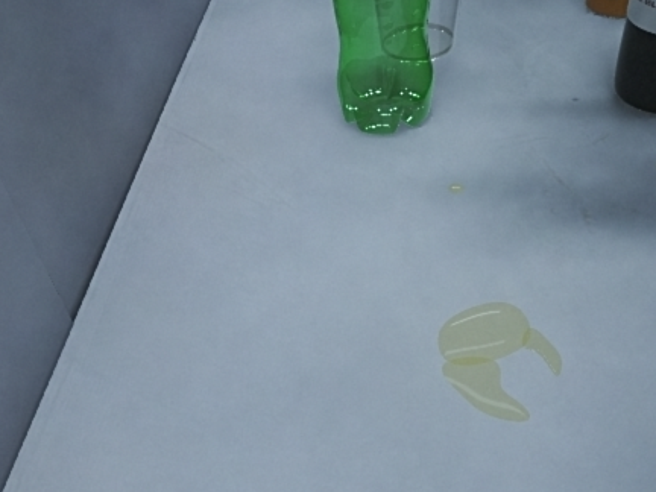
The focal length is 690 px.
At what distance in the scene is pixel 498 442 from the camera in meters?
0.296

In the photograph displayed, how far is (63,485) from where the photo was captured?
0.294 meters

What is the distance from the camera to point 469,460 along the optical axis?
291 mm

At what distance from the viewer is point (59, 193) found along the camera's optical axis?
0.353 meters

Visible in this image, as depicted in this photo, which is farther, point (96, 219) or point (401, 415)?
point (96, 219)

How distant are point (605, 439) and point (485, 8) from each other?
0.383 m

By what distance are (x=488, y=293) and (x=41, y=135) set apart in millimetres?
238

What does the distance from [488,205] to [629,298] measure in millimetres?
89

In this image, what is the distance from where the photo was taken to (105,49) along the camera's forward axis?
41.0 cm

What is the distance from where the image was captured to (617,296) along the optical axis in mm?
347

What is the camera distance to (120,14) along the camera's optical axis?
434 millimetres

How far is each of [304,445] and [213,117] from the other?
276 millimetres

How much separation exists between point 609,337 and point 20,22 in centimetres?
31.2

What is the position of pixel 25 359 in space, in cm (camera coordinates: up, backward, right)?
(-5.4, -31.2, -14.4)

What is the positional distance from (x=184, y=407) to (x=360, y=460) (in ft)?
0.280

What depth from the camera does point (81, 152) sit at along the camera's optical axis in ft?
1.239

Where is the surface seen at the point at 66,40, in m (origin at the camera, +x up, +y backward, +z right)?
(0.113, -0.360, -0.143)

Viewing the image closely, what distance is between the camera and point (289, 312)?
356 mm

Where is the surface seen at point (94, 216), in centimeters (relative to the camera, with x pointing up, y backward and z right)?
(1.8, -39.5, -13.9)
